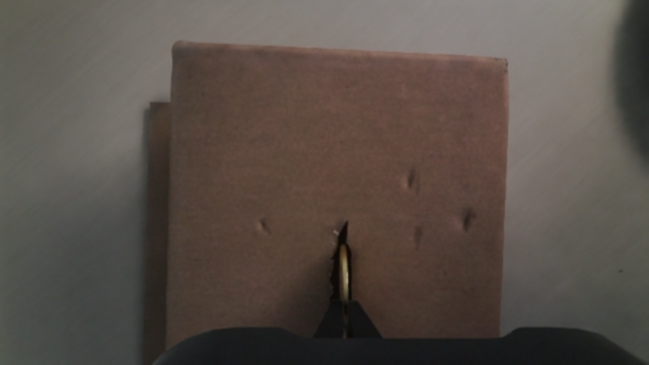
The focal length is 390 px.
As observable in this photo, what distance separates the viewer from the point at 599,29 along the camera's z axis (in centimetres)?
26.1

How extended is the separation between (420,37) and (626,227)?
0.190 m

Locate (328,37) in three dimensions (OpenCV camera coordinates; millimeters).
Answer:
(2, -96, 257)

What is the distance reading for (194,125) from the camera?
0.152 m

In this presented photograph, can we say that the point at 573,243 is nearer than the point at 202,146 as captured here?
No

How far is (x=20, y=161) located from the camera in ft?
0.833

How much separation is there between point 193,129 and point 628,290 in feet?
0.978

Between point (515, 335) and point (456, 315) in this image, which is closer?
point (515, 335)

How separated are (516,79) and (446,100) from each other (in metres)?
0.139

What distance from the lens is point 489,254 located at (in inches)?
6.14

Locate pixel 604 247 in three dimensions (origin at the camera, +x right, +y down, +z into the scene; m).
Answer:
(0.191, 0.044, 0.265)

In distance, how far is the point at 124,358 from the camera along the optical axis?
25.9 cm

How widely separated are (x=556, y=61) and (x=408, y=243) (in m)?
0.193

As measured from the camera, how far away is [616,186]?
0.264 meters

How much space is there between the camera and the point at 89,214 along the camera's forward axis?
25.6 centimetres

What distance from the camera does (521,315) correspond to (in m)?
0.265
